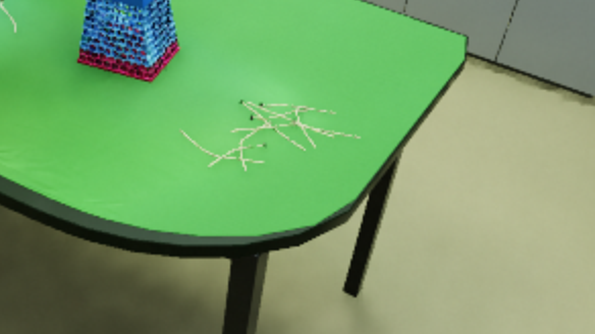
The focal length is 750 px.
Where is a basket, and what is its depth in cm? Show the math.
Position in the image: (109, 56)
Endpoints: (85, 10), (174, 32)
Apparent size = √((174 − 85)² + (32 − 10)²) = 92 px
Real size ≈ 15.9 cm
Distance from the camera = focal length × real size ÷ apparent size = 750 × 15.9 ÷ 92 = 129.6 cm
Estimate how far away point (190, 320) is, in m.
1.838
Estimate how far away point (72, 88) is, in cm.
120.4
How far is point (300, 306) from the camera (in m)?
1.912
